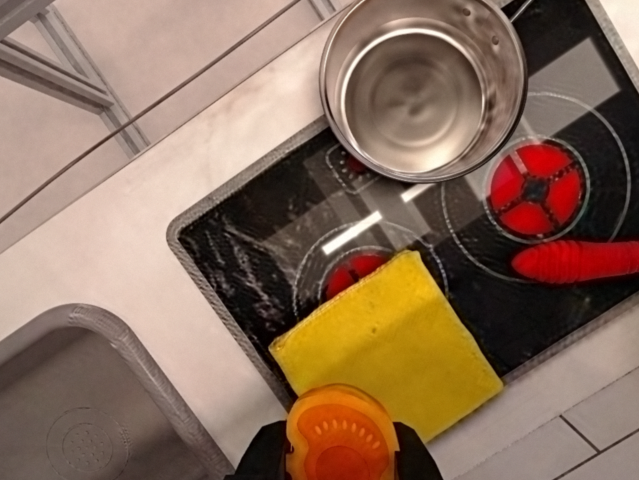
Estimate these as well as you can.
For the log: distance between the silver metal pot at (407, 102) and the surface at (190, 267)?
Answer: Approx. 15.5 centimetres.
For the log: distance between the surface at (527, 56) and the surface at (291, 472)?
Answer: Approx. 23.4 centimetres.
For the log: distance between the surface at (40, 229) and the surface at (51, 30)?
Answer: Approx. 72.5 centimetres.
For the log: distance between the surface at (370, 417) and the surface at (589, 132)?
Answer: Approx. 19.4 centimetres.
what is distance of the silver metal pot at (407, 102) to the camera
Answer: Approx. 19.6 centimetres.
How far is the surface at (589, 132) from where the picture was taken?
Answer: Approx. 19.3 centimetres.
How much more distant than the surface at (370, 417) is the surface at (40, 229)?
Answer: Approx. 10.1 centimetres.
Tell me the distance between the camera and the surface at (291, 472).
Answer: Approx. 13.6 centimetres.
